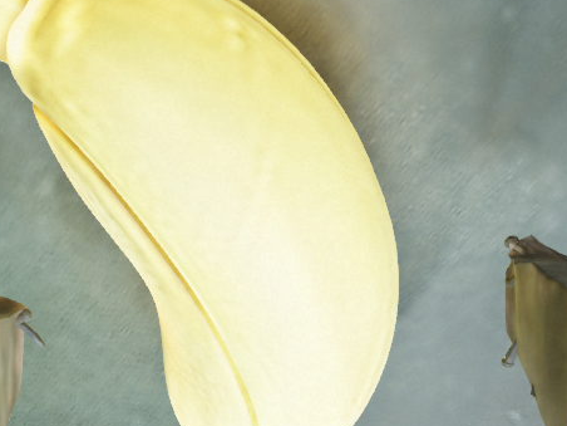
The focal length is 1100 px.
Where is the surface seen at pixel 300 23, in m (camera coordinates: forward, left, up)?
(0.145, -0.002, 0.025)

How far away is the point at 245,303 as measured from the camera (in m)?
0.130

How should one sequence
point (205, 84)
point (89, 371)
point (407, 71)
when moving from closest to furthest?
point (205, 84), point (407, 71), point (89, 371)

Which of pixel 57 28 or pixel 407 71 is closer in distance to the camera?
pixel 57 28

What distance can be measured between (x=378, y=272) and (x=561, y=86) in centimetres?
4.0

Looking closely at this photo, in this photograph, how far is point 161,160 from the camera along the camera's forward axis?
0.120m

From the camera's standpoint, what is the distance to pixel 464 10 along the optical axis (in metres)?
0.147

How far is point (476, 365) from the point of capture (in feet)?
0.634

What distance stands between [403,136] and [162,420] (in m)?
0.072

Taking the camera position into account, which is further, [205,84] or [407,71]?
[407,71]

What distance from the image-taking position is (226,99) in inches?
4.72

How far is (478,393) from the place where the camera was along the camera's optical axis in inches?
7.82

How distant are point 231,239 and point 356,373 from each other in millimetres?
31

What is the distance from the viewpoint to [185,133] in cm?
11.9

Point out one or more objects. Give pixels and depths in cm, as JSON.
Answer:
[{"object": "yellow banana toy", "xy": [257, 362], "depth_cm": 13.7}]

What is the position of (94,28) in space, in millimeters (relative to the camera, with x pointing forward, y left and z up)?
(120, 20, 20)

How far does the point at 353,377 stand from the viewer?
14.5 cm

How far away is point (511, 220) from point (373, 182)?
0.139ft
